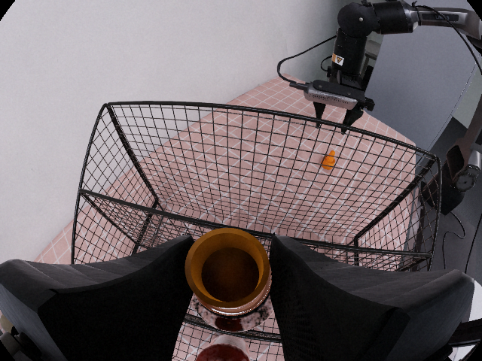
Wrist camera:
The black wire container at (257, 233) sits 5.4 centimetres from the gripper's fingertips.
